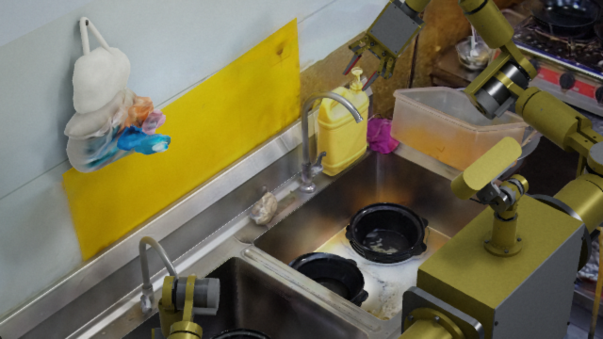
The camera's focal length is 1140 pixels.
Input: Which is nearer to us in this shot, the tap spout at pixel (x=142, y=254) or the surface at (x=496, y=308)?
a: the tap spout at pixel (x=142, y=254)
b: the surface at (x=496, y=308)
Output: b
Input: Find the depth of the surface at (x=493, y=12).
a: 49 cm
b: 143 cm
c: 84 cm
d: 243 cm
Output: d
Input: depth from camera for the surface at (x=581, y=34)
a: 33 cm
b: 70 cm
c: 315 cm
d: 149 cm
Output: c
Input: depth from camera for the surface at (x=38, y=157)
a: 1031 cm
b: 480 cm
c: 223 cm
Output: c
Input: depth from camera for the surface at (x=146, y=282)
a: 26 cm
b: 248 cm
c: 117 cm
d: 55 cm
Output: b
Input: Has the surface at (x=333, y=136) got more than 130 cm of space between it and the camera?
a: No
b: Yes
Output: b
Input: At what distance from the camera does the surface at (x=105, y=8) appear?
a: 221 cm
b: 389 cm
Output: a
